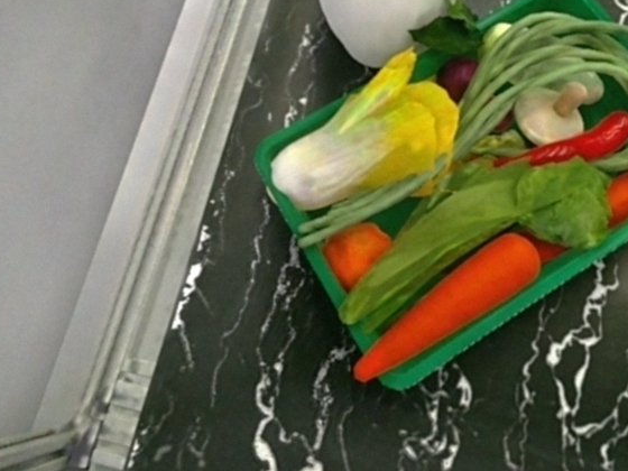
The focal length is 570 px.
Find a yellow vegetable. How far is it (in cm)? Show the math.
Pixel: (361, 137)
Endpoints: (330, 204), (451, 101)
Apparent size = sqrt((451 - 330)^2 + (204 - 101)^2) = 159 px
Actual size ≈ 14.3 cm
Depth = focal length * actual size / apparent size = 570 * 14.3 / 159 = 51.3 cm
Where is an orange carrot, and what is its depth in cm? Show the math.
Pixel: (477, 275)
Endpoints: (354, 373), (533, 245)
Apparent size = sqrt((533 - 354)^2 + (373 - 245)^2) = 220 px
Actual size ≈ 17.7 cm
Depth = focal length * actual size / apparent size = 570 * 17.7 / 220 = 45.9 cm
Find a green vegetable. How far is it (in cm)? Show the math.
Pixel: (554, 223)
Endpoints: (563, 198), (598, 245)
Apparent size = sqrt((598 - 563)^2 + (245 - 198)^2) = 59 px
Actual size ≈ 4.8 cm
Depth = focal length * actual size / apparent size = 570 * 4.8 / 59 = 46.4 cm
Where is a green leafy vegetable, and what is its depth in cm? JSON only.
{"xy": [459, 214], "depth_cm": 48.8}
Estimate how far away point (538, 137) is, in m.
0.521
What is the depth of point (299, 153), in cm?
50.3
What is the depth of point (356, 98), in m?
0.515
